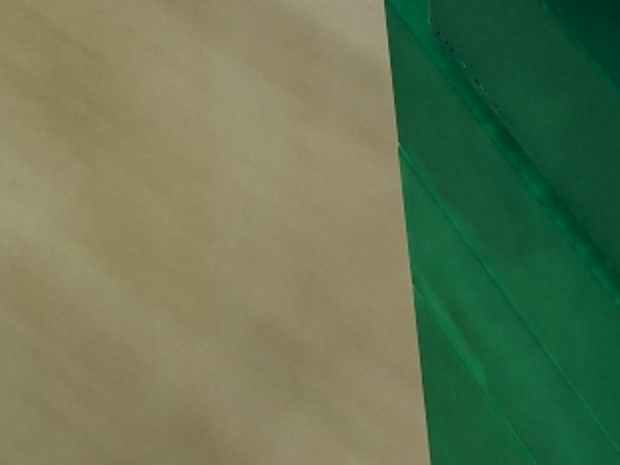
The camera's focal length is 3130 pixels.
Operator: What's the range from the camera to the surface at <308, 125> (millimetres)?
Robot: About 482 mm.
Operator: What's the range from the camera to the surface at <529, 151> (millimetres)?
Robot: About 285 mm.
Operator: What's the range from the camera to the surface at <315, 367> (millimetres)?
Robot: About 438 mm.
Operator: What's the range from the camera to the surface at <579, 54> (millimetres)?
Robot: About 264 mm.
Operator: What's the range from the camera to the surface at <609, 436> (millimetres)?
Robot: About 284 mm.
